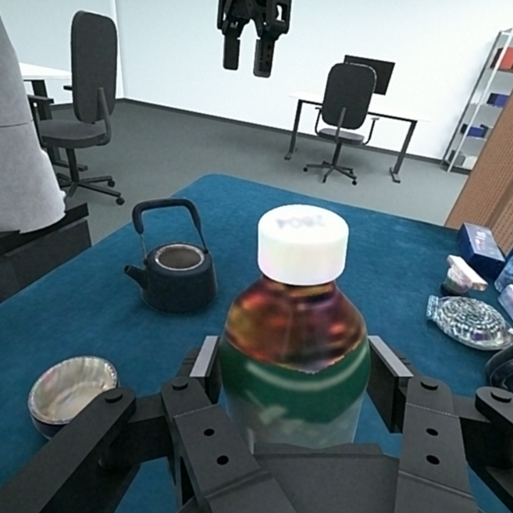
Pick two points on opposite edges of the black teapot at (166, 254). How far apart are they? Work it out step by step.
Physical size ≈ 14.5 cm
Endpoints: (157, 199), (176, 313)
Size in the image = √((176 − 157)² + (313 − 199)²) = 116 px
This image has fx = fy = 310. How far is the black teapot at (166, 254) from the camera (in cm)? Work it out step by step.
Depth = focal length × physical size / size in the image = 310 × 14.5 / 116 = 38.8 cm
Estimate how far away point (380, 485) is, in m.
0.065
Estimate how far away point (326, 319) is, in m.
0.104
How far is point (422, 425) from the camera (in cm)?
7.4
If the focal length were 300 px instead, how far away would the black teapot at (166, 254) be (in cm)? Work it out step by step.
Depth = focal length × physical size / size in the image = 300 × 14.5 / 116 = 37.5 cm
